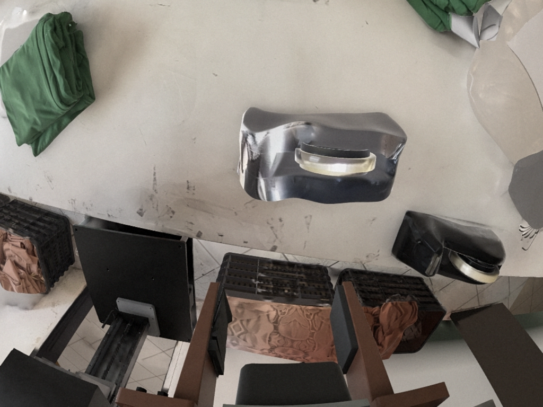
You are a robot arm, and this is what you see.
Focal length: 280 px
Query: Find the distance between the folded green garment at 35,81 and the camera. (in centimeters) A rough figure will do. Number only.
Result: 26
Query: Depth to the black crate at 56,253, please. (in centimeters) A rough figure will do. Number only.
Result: 119
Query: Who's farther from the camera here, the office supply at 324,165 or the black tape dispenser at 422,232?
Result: black tape dispenser
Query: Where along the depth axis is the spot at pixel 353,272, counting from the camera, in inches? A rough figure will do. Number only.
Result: 54
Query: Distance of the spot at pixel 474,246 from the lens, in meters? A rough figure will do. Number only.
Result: 0.32
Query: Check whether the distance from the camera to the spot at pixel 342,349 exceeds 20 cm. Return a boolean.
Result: false
